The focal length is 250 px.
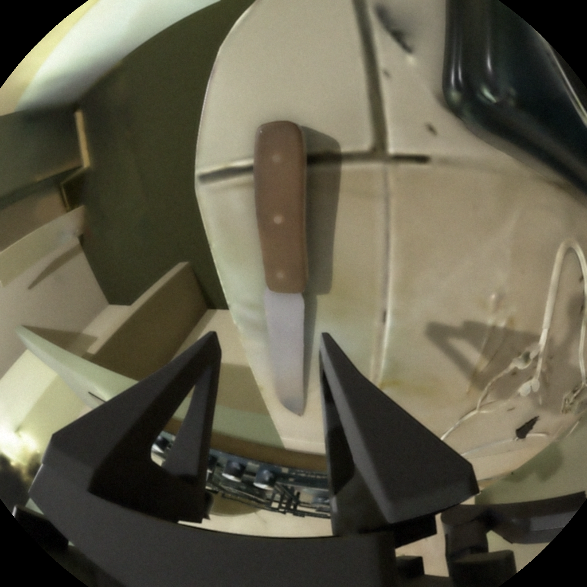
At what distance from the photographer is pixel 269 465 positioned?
0.341m

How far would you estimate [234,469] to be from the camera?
0.368m

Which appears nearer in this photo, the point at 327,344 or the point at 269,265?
the point at 327,344

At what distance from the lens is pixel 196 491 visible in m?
0.063

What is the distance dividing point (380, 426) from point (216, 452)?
44.6 centimetres

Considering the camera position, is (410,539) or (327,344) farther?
(327,344)

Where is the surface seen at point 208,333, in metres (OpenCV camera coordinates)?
(-0.034, 0.016, 0.094)

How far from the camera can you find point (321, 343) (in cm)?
9.4

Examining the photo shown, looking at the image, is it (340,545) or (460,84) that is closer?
(340,545)

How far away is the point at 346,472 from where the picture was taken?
69 mm

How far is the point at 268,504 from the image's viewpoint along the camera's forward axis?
16.88 inches

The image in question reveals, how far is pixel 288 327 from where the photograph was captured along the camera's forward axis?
0.212m

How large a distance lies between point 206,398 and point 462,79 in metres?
0.193

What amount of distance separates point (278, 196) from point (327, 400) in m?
0.114

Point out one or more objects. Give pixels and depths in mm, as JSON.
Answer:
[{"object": "knife", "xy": [286, 259], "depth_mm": 165}, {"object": "white cord", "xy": [524, 389], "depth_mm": 140}]

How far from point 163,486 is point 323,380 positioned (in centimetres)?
6.7

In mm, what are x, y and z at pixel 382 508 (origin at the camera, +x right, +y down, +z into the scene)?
(14, 35, 27)

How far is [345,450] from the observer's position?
0.074 m
